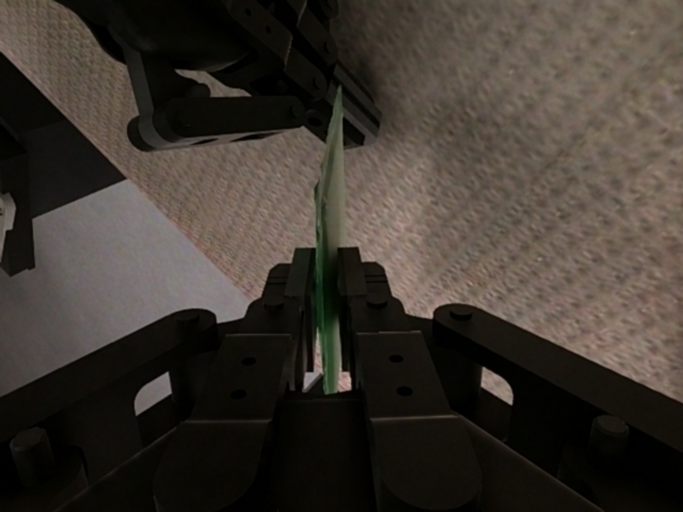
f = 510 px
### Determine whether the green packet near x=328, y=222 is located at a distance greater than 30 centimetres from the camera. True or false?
false

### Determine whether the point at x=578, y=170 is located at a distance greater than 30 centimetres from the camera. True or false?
false

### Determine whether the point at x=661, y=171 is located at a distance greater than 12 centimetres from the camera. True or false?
true

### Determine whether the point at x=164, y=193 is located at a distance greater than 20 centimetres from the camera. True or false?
true

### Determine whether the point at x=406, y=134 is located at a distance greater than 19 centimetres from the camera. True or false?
true

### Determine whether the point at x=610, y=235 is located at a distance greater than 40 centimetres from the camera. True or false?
false

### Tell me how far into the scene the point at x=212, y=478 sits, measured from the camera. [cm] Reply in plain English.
The distance between the lens and the point at x=212, y=478 is 5.9 centimetres.

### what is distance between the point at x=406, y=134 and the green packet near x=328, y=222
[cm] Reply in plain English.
A straight line from the point at x=406, y=134 to the green packet near x=328, y=222 would be 12.1 centimetres long.

